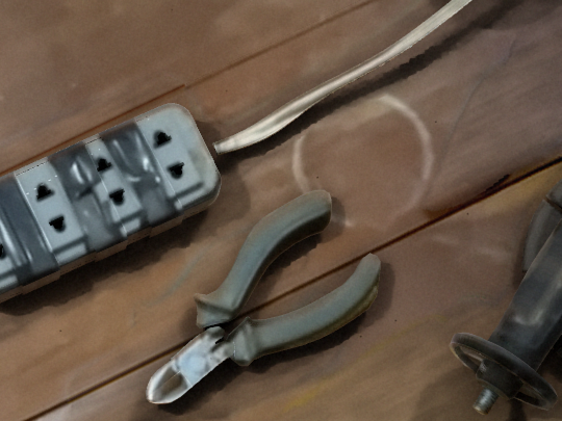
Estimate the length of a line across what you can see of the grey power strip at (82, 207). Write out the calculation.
True span ≈ 5.4 cm
Opposite edges: (57, 151), (105, 257)
Apparent span = √((105 − 57)² + (257 − 151)²) = 116 px
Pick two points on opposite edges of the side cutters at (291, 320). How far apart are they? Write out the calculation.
True span ≈ 11.9 cm
Opposite edges: (146, 388), (379, 279)
Apparent span = √((379 − 146)² + (388 − 279)²) = 257 px
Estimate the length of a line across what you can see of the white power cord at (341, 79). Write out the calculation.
True span ≈ 13.5 cm
Opposite edges: (216, 154), (465, 6)
Apparent span = √((465 − 216)² + (154 − 6)²) = 290 px
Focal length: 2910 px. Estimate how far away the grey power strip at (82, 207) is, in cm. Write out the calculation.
Distance from the camera = focal length × true span / apparent span = 2910 × 5.4 / 116 = 135.5 cm
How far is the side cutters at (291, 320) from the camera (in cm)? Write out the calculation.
Distance from the camera = focal length × true span / apparent span = 2910 × 11.9 / 257 = 134.7 cm
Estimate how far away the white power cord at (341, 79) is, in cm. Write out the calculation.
Distance from the camera = focal length × true span / apparent span = 2910 × 13.5 / 290 = 135.5 cm
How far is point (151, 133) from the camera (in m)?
1.338
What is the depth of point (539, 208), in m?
1.363
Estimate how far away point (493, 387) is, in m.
1.323
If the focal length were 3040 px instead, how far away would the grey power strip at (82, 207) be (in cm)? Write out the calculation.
Distance from the camera = focal length × true span / apparent span = 3040 × 5.4 / 116 = 141.5 cm
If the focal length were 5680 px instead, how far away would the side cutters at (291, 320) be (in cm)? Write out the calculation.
Distance from the camera = focal length × true span / apparent span = 5680 × 11.9 / 257 = 263.0 cm
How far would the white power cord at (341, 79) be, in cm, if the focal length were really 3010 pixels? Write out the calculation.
Distance from the camera = focal length × true span / apparent span = 3010 × 13.5 / 290 = 140.1 cm
